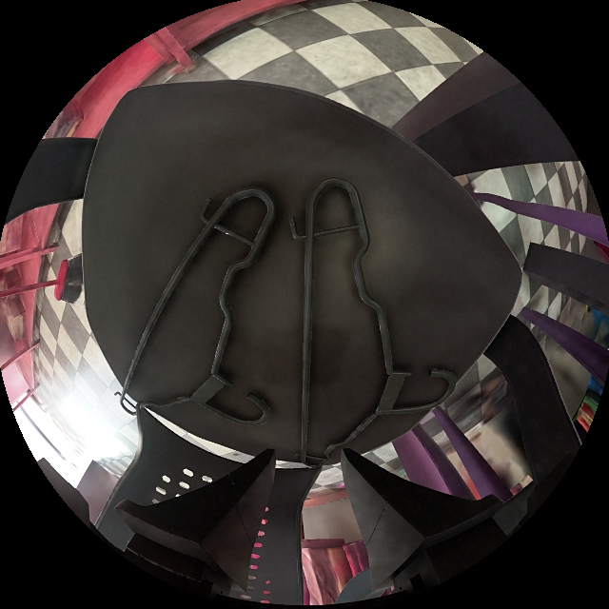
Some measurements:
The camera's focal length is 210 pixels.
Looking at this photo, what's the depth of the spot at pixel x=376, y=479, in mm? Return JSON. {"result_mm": 54}
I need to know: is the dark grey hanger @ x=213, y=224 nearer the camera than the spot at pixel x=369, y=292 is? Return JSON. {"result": true}
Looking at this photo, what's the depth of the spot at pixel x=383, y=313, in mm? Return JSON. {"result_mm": 151}
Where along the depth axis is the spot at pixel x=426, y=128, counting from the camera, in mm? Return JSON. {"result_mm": 248}
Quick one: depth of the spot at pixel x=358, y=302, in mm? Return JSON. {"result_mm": 163}
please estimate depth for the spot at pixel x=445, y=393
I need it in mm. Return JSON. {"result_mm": 184}
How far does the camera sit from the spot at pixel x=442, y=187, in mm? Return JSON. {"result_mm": 137}
